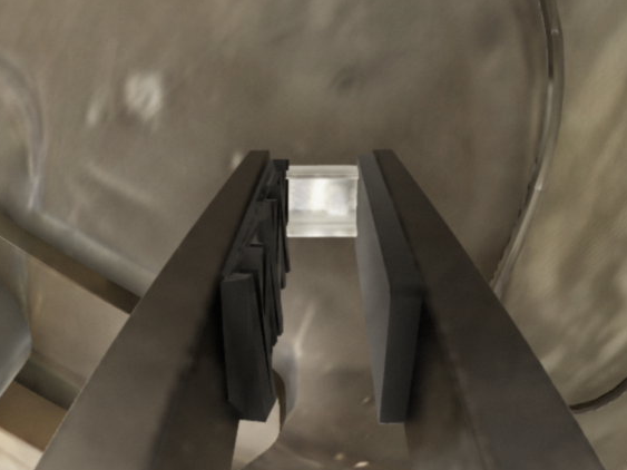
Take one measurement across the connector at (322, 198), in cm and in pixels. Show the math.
True size: about 1.3 cm
Endpoints: (322, 165), (322, 236)
Apparent size = 236 - 165 = 71 px
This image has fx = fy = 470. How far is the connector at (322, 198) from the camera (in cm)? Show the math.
Distance = focal length * true size / apparent size = 470 * 1.3 / 71 = 8.6 cm
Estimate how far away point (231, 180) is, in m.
0.069
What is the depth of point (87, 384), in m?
0.029
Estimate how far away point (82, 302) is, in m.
0.127
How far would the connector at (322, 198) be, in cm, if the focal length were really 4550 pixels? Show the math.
Distance = focal length * true size / apparent size = 4550 * 1.3 / 71 = 83.3 cm
